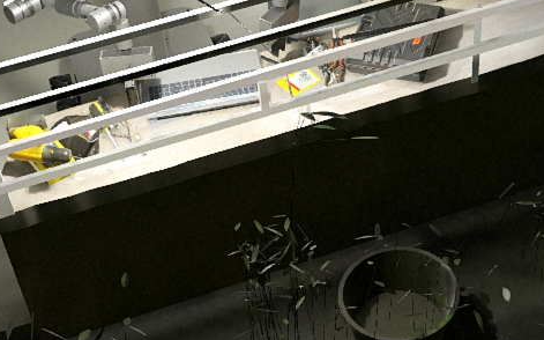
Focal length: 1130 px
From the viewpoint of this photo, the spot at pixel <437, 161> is 3.57 m away.
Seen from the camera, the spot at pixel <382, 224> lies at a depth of 3.69 m.
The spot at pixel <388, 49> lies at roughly 3.36 m from the camera.
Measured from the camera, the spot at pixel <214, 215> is 3.39 m away.
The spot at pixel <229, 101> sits 3.33 m from the camera.
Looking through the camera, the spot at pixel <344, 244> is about 3.69 m away.
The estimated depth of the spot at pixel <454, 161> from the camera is 3.60 m.
